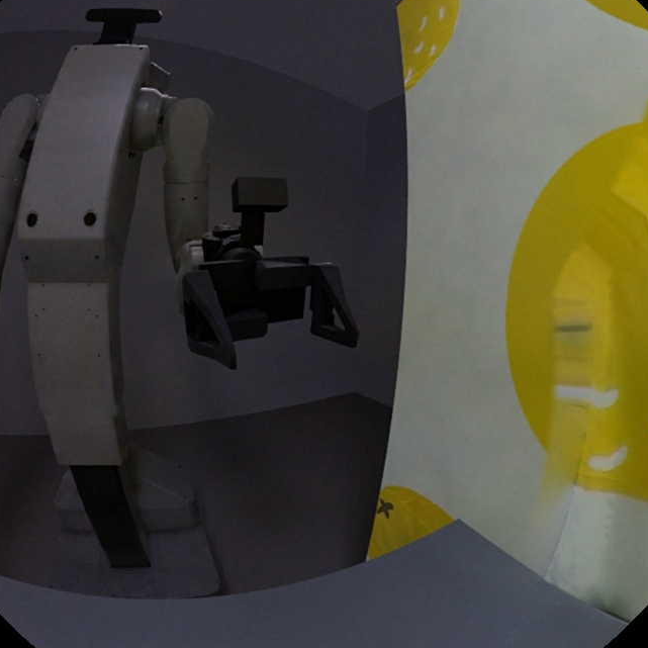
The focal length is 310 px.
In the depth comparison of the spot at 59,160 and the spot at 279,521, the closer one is the spot at 59,160.
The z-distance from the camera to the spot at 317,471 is 159 centimeters.
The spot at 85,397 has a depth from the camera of 46 centimeters.
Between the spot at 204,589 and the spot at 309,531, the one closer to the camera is the spot at 204,589.
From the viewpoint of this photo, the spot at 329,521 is 118 centimeters away.
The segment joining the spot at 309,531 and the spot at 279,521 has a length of 15 centimeters.
